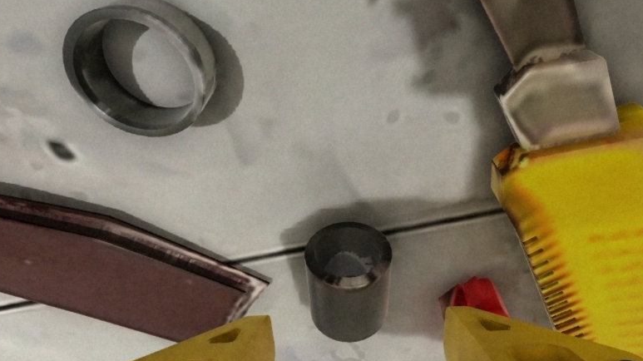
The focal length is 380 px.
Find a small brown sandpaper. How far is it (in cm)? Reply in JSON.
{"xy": [184, 287], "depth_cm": 12.3}
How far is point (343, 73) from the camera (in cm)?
8.9
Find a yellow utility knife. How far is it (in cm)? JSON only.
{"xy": [591, 208], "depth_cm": 9.8}
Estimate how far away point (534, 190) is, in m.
0.09
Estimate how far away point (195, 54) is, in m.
0.07
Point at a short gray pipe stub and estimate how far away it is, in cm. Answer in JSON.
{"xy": [354, 304], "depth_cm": 10.0}
